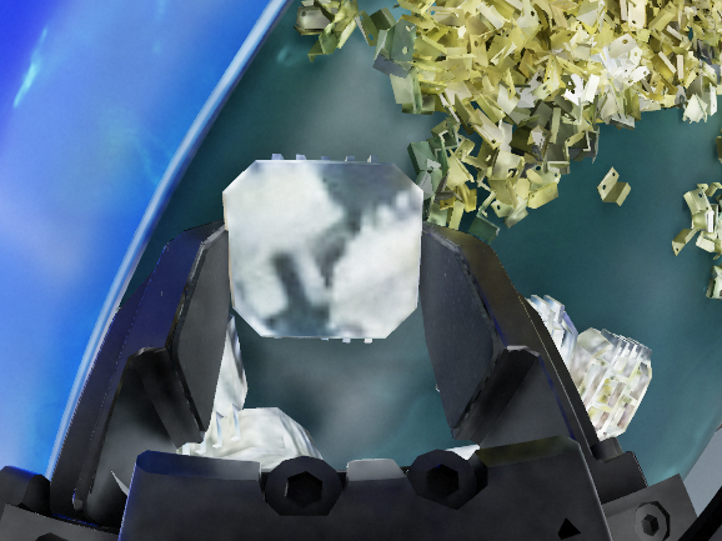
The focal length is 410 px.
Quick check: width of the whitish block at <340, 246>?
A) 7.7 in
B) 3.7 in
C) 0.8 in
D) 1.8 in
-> D) 1.8 in
